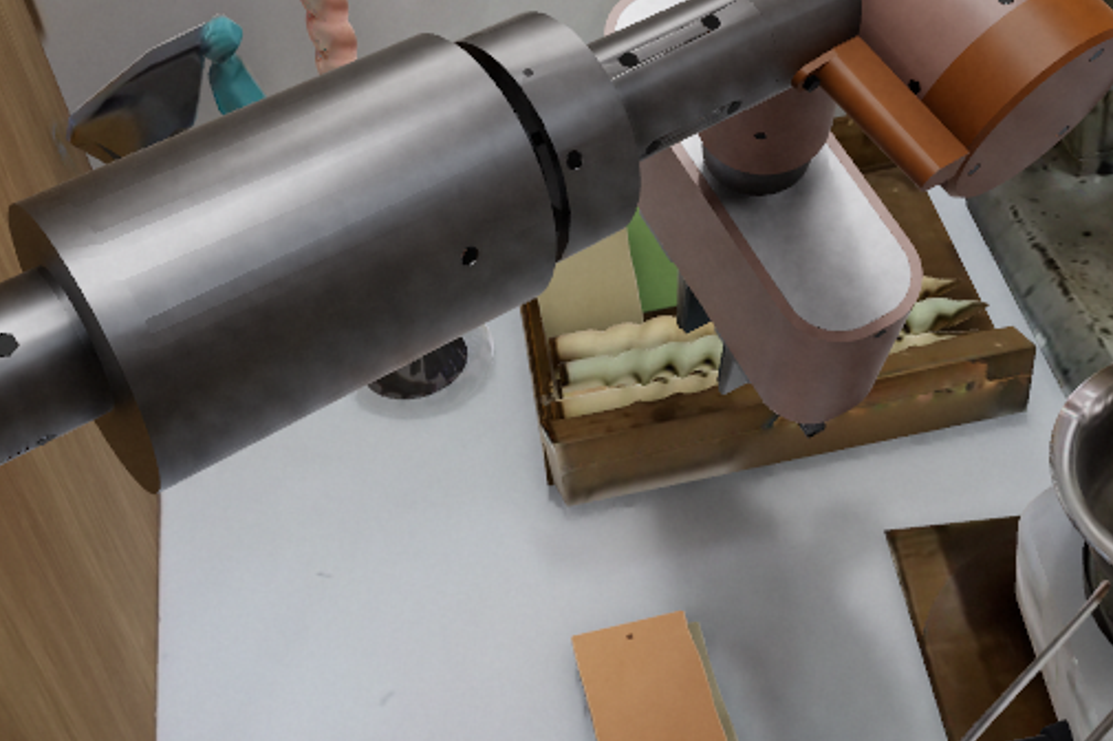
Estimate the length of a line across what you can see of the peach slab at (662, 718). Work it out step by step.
Physical span ~ 4.9 cm
Opposite edges: (595, 736), (713, 706)
Span in the image = sqrt((713 - 595)**2 + (736 - 706)**2) = 122 px
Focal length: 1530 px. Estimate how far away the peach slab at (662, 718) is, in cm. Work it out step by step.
Depth = focal length * physical span / span in the image = 1530 * 4.9 / 122 = 61.5 cm
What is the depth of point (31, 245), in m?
0.279
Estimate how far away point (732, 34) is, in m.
0.331
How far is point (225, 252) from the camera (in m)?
0.266
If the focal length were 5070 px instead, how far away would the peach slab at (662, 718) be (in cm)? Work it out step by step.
Depth = focal length * physical span / span in the image = 5070 * 4.9 / 122 = 203.6 cm
